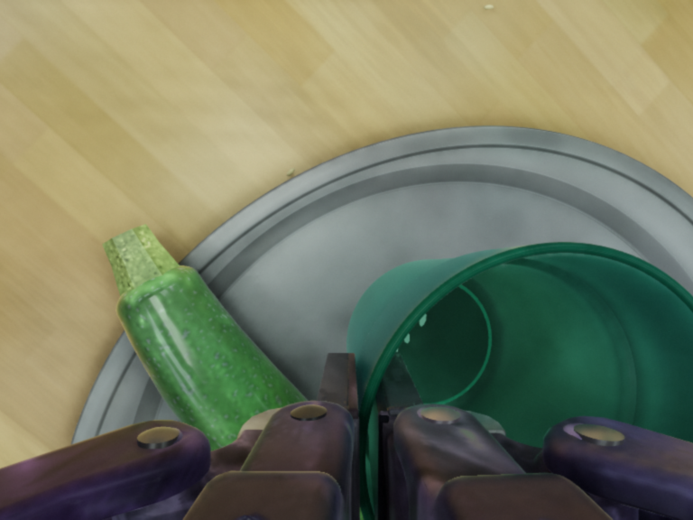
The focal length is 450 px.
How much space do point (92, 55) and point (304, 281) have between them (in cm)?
13.1

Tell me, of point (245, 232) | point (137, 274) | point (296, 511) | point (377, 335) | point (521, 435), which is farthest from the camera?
point (245, 232)

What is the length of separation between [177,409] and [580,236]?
19.4 cm

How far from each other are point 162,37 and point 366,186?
0.353ft

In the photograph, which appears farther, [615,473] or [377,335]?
[377,335]

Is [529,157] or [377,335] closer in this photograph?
[377,335]

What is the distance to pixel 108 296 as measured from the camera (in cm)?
19.6

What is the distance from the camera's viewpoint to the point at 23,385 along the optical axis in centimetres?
19.4

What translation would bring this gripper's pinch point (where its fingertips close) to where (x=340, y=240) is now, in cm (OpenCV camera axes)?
(-0.6, -4.1, 9.8)

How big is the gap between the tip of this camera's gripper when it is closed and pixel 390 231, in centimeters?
11.1

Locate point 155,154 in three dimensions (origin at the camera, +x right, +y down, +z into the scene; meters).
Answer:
(-0.083, -0.045, 0.195)

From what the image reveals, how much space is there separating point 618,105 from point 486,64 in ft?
0.226

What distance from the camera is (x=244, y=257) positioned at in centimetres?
19.6

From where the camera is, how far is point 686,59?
222 millimetres

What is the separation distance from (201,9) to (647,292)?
0.645ft

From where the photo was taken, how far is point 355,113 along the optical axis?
204 mm

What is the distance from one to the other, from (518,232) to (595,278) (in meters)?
0.119

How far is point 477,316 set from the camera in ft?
0.536

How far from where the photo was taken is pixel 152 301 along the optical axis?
6.19 inches

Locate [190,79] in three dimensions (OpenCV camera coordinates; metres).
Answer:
(-0.067, -0.078, 0.195)

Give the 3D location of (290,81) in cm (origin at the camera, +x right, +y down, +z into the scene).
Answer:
(-2.5, -7.9, 20.0)

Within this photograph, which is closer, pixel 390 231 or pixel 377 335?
pixel 377 335

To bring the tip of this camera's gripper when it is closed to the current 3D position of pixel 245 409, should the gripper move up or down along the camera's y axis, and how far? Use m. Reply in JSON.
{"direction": "down", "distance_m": 0.021}

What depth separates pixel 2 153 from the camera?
0.188 m

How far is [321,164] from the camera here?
19.3cm

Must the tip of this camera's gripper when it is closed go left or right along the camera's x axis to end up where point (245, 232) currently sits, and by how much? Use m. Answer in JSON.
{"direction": "left", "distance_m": 0.046}

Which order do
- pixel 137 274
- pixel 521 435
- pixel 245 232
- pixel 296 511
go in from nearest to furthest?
pixel 296 511, pixel 521 435, pixel 137 274, pixel 245 232
